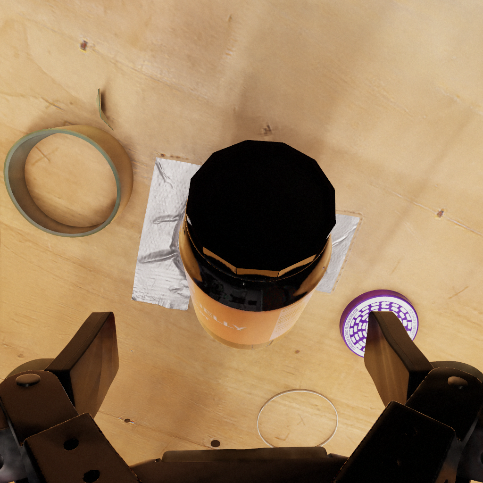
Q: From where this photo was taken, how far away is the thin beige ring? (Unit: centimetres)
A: 41.8
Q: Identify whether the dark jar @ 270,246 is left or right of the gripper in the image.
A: right
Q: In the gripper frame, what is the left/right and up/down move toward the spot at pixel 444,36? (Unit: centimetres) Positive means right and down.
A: [+13.8, -12.5]
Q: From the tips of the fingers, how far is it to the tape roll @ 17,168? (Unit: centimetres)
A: 23.8
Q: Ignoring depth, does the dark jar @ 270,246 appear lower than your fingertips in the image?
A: no
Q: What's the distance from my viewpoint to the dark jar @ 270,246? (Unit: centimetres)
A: 16.9
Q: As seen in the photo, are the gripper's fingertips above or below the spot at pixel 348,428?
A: above
